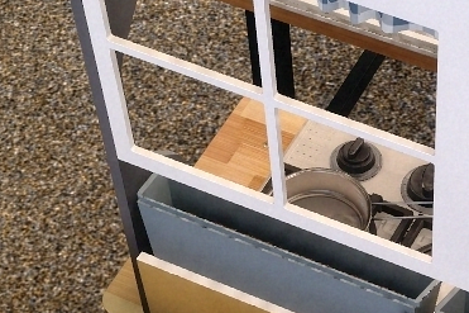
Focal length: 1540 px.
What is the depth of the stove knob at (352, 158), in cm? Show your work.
Physical size ≈ 3.4 cm
Edges: (338, 166), (372, 149)
Apparent size = √((372 − 338)² + (166 − 149)²) = 38 px
Depth = focal length × physical size ÷ apparent size = 1540 × 3.4 ÷ 38 = 137.8 cm
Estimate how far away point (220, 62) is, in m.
2.264
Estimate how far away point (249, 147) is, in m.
1.468
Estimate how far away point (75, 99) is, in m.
2.228
